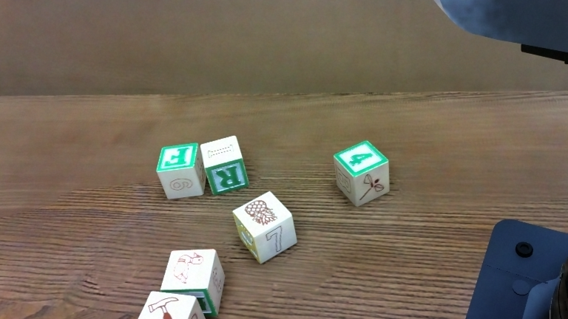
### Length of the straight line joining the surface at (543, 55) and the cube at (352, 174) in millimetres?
293 mm

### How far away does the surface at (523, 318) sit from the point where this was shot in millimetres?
166 mm

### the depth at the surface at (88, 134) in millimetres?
514 mm

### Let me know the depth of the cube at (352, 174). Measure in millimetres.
369 mm

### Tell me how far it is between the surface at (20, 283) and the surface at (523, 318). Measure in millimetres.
342 mm

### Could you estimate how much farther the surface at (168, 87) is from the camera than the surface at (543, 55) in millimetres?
495 mm

